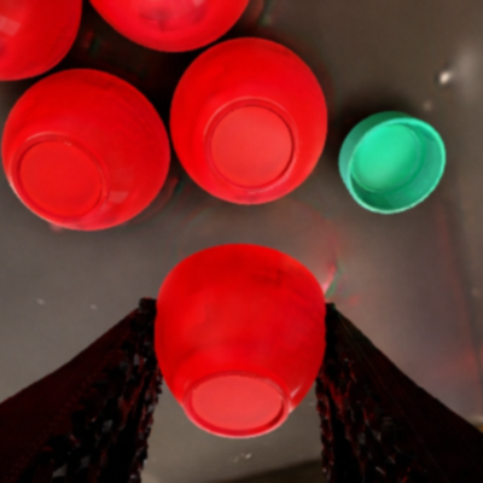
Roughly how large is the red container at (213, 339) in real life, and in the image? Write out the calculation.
Physical span ≈ 4.0 cm
Opposite edges: (240, 243), (240, 438)
Span in pixels = 438 − 243 = 195 px
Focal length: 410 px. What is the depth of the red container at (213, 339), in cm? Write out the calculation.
Distance = focal length × physical span ÷ span in pixels = 410 × 4.0 ÷ 195 = 8.4 cm
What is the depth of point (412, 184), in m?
0.119
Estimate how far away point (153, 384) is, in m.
0.092
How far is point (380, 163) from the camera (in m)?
0.117
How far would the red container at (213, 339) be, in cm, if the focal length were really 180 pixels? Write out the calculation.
Distance = focal length × physical span ÷ span in pixels = 180 × 4.0 ÷ 195 = 3.7 cm
